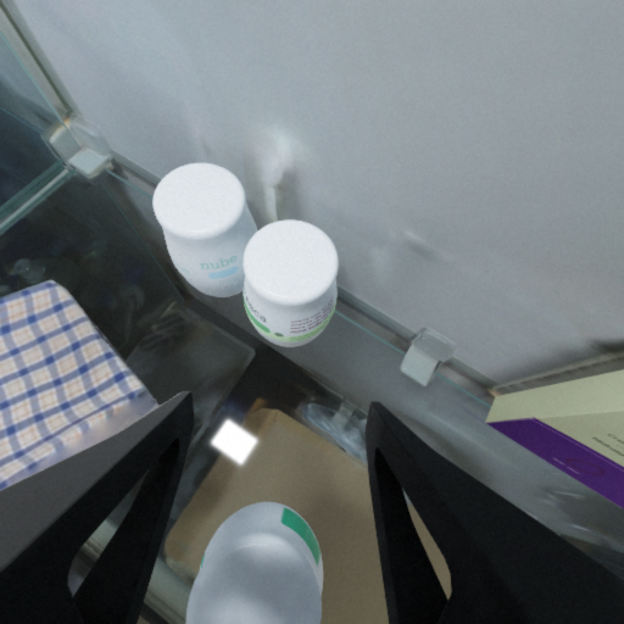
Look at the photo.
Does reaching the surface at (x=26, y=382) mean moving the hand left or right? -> left
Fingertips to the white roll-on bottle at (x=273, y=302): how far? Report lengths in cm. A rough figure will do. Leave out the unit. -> 6
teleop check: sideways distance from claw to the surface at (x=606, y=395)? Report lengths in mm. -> right by 133
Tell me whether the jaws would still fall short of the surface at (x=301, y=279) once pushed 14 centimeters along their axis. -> No.
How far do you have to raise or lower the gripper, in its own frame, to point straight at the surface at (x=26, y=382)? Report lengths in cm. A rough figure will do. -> down by 5
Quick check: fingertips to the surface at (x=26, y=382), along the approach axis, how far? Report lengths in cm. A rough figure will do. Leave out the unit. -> 8
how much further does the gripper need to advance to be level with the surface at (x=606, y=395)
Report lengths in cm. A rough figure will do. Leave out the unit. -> 2
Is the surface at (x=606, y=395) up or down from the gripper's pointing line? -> down
